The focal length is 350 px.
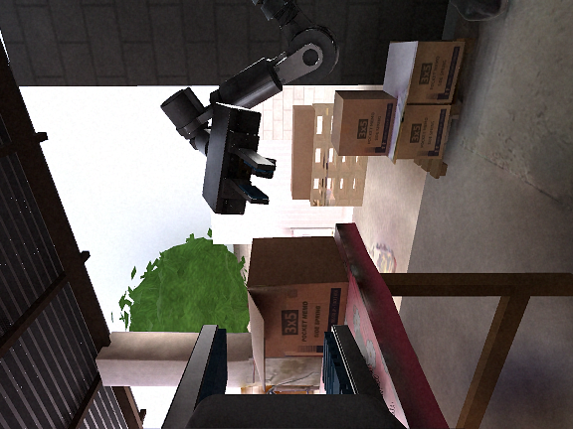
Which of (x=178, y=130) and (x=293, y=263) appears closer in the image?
(x=178, y=130)

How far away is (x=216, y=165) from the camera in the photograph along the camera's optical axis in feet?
1.567

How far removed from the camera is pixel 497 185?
5.547 ft

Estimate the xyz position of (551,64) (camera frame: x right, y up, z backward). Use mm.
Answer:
(999, 572, -1379)

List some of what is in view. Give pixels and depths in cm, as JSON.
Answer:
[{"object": "large open brown carton", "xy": [289, 287], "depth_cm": 103.4}]

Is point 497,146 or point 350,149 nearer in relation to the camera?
point 497,146

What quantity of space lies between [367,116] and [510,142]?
68.7 centimetres

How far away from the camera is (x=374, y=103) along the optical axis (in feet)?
6.303

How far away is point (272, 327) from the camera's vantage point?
1100 mm

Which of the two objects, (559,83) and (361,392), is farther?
(559,83)

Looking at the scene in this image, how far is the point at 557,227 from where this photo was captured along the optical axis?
4.441ft

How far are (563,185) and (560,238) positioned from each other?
197 mm

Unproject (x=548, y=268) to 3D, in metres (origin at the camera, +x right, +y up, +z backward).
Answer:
(1.000, -0.208, -1.396)

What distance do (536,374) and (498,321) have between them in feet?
1.190

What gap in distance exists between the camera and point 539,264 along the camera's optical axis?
144.0 cm

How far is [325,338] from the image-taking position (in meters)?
0.126

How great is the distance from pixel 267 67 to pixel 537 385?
1.652 m

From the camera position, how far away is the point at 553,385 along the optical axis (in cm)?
137.4
